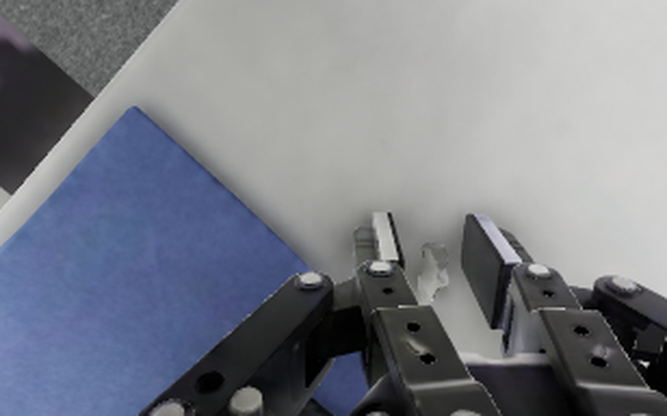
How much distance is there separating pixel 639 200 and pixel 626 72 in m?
0.045

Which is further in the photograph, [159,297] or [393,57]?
[159,297]

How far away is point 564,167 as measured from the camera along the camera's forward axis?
16.0 cm

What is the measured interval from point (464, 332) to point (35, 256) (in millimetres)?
160

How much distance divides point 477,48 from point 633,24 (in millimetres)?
48

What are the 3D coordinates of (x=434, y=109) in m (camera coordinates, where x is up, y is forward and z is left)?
(0.033, 0.153, -0.033)

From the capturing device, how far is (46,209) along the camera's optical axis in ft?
0.528

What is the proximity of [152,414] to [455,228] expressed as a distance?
11.9cm

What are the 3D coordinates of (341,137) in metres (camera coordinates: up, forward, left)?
(0.024, 0.157, -0.002)

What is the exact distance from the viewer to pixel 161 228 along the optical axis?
16.3cm

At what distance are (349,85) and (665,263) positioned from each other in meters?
0.132

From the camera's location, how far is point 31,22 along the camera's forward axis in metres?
0.977

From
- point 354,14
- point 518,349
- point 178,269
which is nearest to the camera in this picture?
point 518,349

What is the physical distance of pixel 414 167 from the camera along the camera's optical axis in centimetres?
16.1

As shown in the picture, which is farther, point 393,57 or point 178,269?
point 178,269

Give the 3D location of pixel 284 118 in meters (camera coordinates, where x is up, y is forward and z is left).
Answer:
(0.030, 0.154, 0.016)

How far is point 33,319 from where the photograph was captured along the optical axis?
7.00 inches

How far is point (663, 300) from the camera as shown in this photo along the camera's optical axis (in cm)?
11.3

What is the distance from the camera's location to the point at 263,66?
0.485ft

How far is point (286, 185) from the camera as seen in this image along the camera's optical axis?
0.163m

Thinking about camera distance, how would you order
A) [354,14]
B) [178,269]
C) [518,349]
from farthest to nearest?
[178,269] > [354,14] > [518,349]

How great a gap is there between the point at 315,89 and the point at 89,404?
0.504 feet

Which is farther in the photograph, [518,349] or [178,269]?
[178,269]
